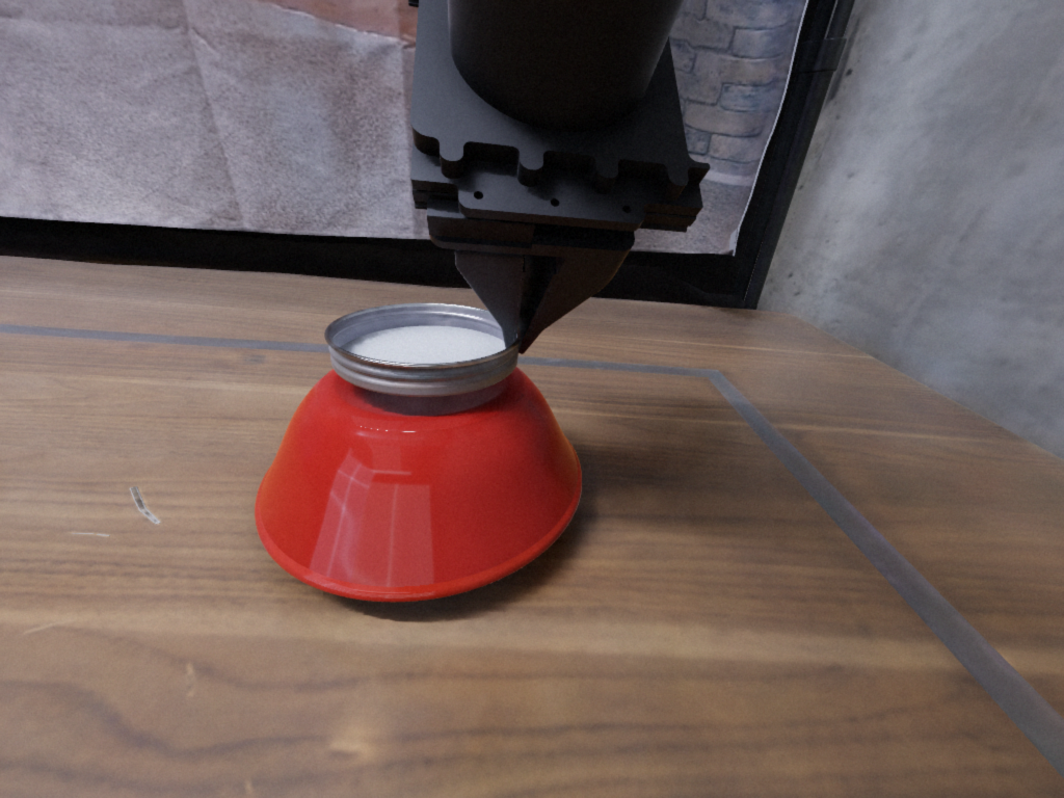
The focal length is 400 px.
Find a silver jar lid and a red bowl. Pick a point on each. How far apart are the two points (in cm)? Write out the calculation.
Silver jar lid: at (416, 361), depth ~ 17.8 cm
Red bowl: at (398, 525), depth ~ 14.5 cm
Offset across the image ~ 6.4 cm
Depth offset = 17.8 - 14.5 = 3.3 cm
Distance = sqrt(offset across the image**2 + depth offset**2) = sqrt(6.4**2 + 3.3**2) = 7.2 cm
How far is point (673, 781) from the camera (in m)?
0.121
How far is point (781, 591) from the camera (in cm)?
18.2
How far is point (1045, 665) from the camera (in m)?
0.161
